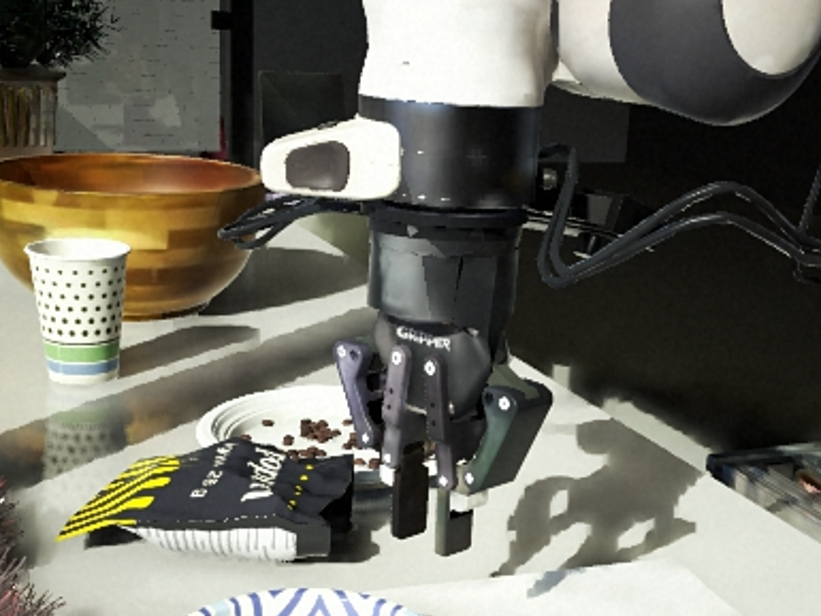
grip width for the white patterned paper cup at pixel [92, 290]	7.0 centimeters
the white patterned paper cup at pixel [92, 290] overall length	13.5 centimeters
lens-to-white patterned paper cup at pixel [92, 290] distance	111.1 centimeters
